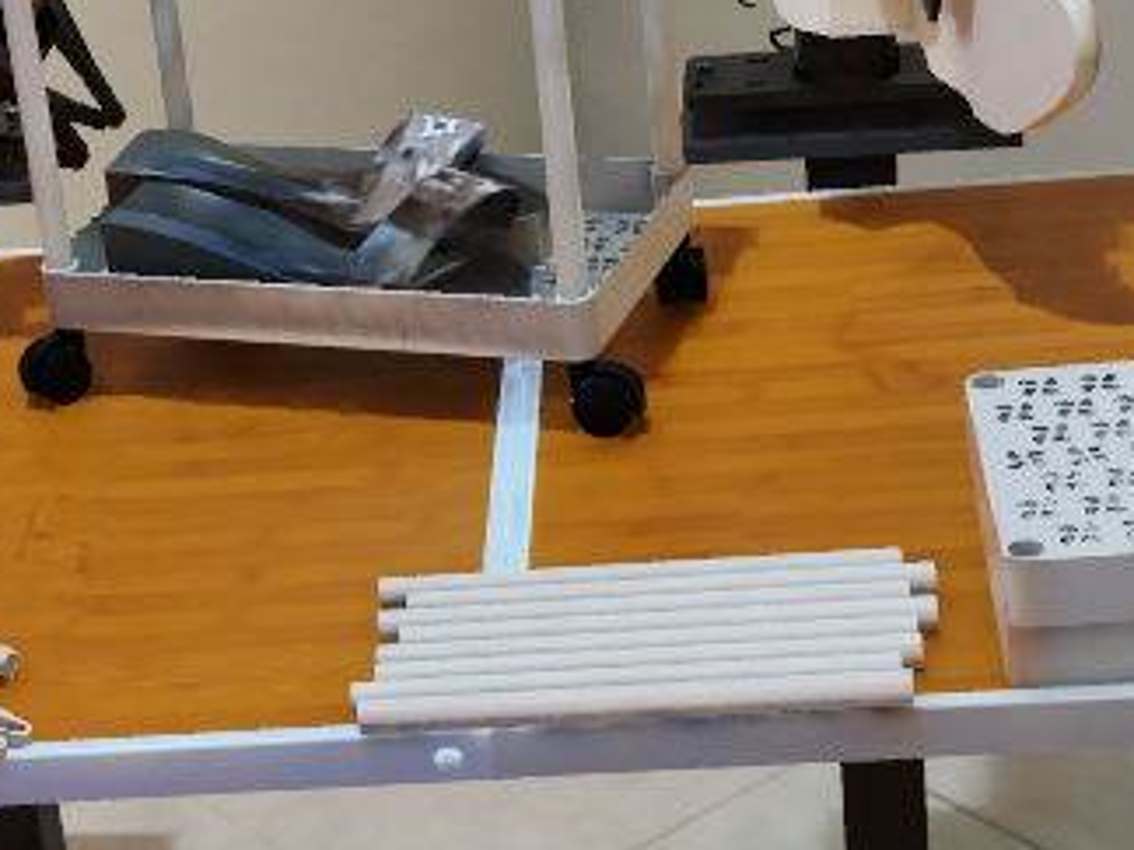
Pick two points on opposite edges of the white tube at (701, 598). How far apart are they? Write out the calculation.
Actual size ≈ 24.9 cm
Opposite edges: (378, 627), (907, 580)
Size in the image = sqrt((907 - 378)^2 + (627 - 580)^2) = 531 px
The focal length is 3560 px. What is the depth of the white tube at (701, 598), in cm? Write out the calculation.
Depth = focal length * actual size / size in the image = 3560 * 24.9 / 531 = 166.9 cm
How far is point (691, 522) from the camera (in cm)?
177.5
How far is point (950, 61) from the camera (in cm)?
192.5
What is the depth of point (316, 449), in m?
1.901
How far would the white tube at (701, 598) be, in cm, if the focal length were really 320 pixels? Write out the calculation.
Depth = focal length * actual size / size in the image = 320 * 24.9 / 531 = 15.0 cm
